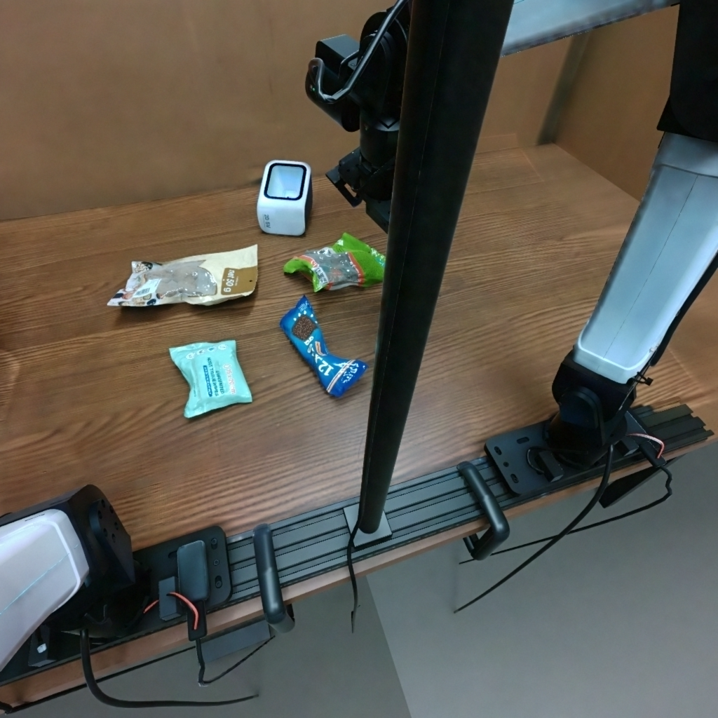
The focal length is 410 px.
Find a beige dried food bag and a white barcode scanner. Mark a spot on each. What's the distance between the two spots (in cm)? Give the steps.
Beige dried food bag: at (220, 274), depth ≈ 67.3 cm
White barcode scanner: at (294, 201), depth ≈ 75.7 cm
Difference across the image ≈ 18.7 cm
Depth difference = 75.7 − 67.3 = 8.4 cm
Total distance = √(difference across the image² + depth difference²) = √(18.7² + 8.4²) = 20.5 cm
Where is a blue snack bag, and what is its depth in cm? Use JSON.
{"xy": [326, 371], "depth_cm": 54.7}
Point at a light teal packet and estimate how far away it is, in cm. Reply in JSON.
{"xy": [219, 383], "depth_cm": 53.6}
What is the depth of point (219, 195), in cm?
88.2
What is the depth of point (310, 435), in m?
0.520
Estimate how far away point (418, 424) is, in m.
0.534
